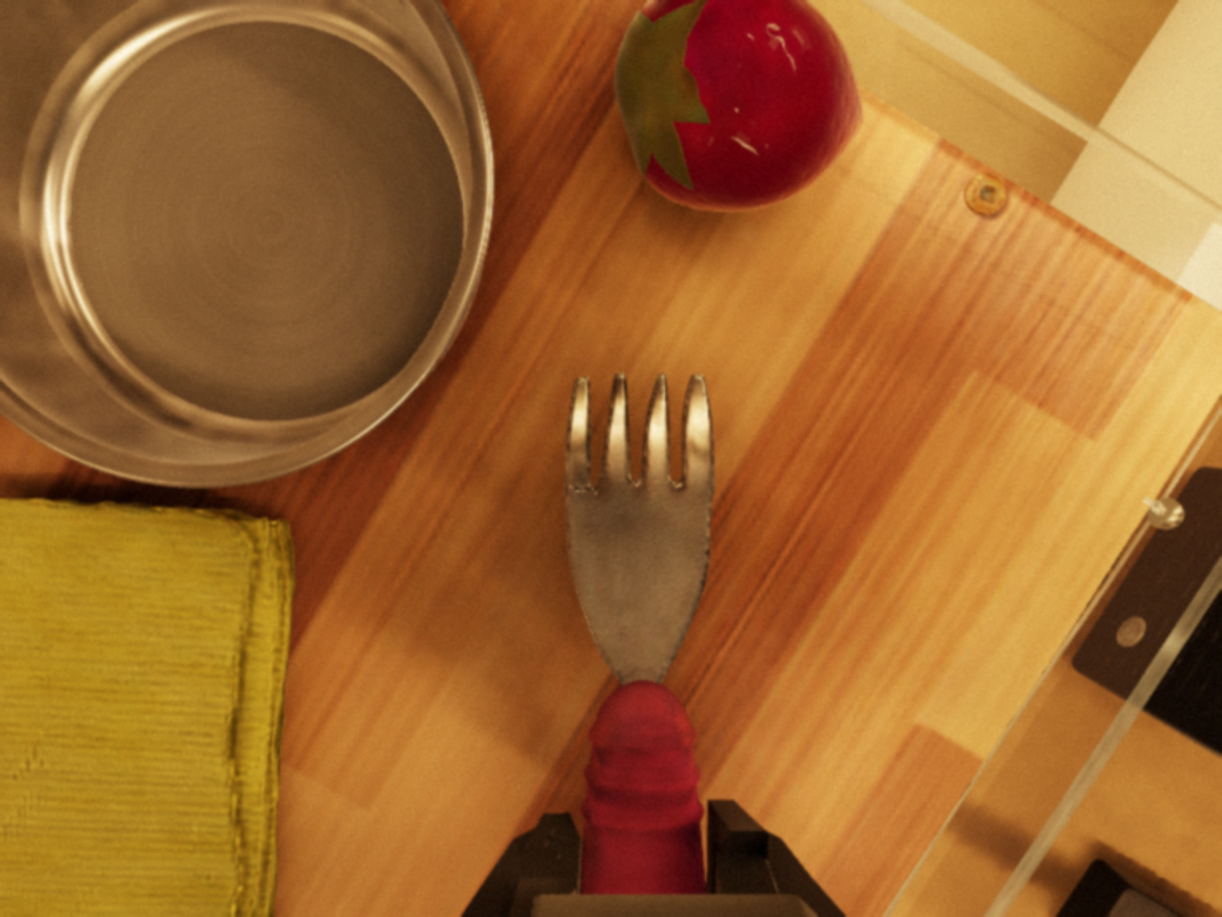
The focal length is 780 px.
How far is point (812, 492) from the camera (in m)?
0.16
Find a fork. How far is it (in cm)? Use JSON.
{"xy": [645, 757], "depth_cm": 12.5}
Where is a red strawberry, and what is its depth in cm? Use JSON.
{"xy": [758, 120], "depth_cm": 11.9}
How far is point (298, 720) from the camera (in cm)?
16.4
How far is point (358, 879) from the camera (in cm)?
16.6
